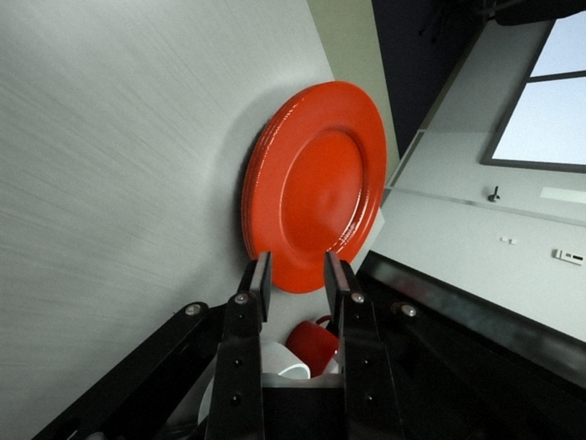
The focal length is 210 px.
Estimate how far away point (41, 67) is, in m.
0.107
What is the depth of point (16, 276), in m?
0.122
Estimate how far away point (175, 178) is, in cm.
16.4
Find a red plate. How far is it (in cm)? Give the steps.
Position in the image: (299, 181)
Edge pixels: (283, 290), (352, 83)
Size in the image = √((352 − 283)² + (290 − 83)²) = 218 px
True size ≈ 24.2 cm
Distance from the camera = focal length × true size ÷ size in the image = 210 × 24.2 ÷ 218 = 23.3 cm
